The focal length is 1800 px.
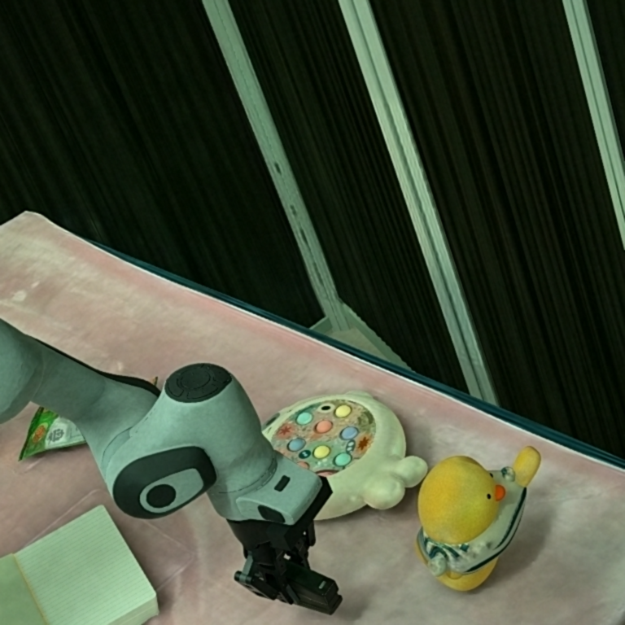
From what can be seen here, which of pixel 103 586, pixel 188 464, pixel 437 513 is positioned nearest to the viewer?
pixel 188 464

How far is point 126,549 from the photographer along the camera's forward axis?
231.2cm

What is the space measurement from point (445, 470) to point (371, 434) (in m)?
0.243

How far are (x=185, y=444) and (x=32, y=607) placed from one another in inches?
19.31

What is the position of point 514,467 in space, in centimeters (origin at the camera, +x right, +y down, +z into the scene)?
(23.6, 18.1, 210.9)

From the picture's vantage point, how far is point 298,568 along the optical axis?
82.60 inches

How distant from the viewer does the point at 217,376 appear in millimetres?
1914

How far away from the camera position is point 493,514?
2063 millimetres

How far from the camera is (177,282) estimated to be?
9.092ft

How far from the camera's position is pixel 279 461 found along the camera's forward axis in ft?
6.521

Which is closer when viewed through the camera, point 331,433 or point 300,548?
point 300,548

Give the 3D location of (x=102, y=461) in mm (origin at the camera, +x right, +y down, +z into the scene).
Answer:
(-226, 160, 1942)

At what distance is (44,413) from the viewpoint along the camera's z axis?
258.8 cm

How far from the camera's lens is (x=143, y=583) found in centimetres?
225.5

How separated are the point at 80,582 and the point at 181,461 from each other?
0.462 metres

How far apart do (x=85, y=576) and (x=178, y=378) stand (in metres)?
0.484

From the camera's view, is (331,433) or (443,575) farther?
(331,433)
